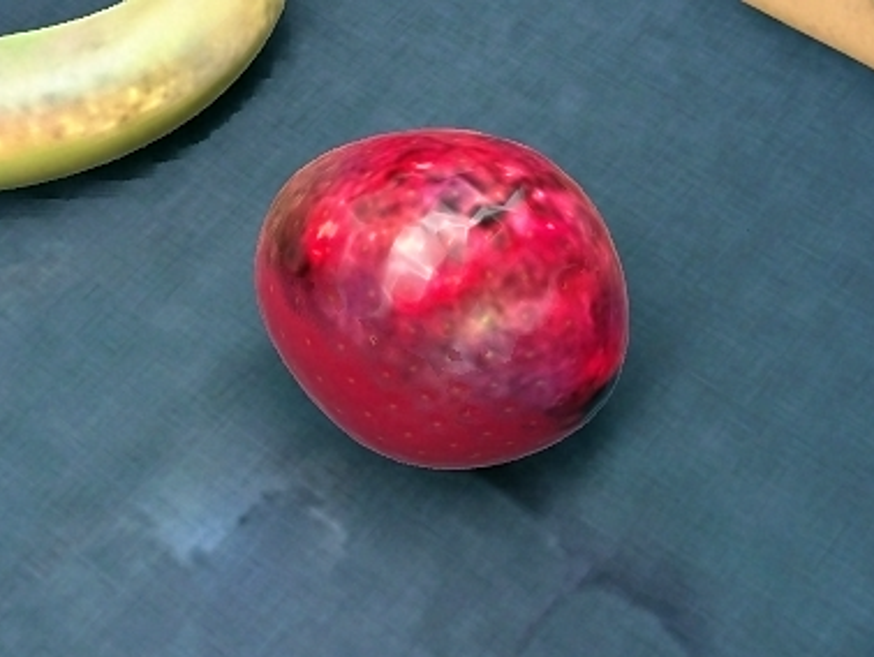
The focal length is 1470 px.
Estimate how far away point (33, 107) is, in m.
0.373
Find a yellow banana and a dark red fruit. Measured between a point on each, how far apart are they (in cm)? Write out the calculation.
Yellow banana: at (130, 93), depth ≈ 37.9 cm
Dark red fruit: at (410, 343), depth ≈ 30.0 cm
Offset across the image ≈ 10.0 cm
Depth offset = 37.9 - 30.0 = 7.9 cm
Distance = sqrt(offset across the image^2 + depth offset^2) = sqrt(10.0^2 + 7.9^2) = 12.7 cm
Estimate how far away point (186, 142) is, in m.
0.406
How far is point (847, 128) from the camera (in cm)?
39.7
